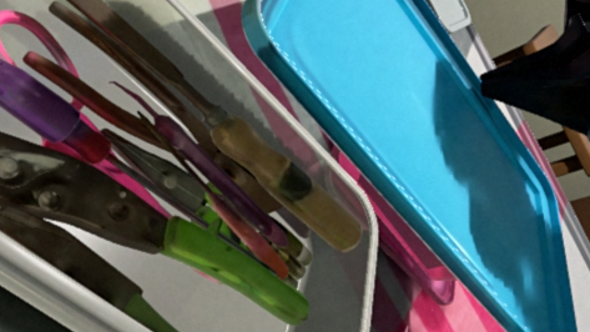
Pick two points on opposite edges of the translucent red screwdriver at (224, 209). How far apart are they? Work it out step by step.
True size ≈ 12.9 cm
Edges: (138, 115), (286, 276)
Size in pixels = √((286 − 138)² + (276 − 115)²) = 219 px
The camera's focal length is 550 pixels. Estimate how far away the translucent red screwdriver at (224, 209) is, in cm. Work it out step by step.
Distance from the camera = focal length × true size / size in pixels = 550 × 12.9 / 219 = 32.4 cm
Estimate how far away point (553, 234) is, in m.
0.402
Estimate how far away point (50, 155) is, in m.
0.246
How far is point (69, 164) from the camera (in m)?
0.251
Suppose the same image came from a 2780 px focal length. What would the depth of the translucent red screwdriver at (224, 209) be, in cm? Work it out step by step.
Distance from the camera = focal length × true size / size in pixels = 2780 × 12.9 / 219 = 163.8 cm
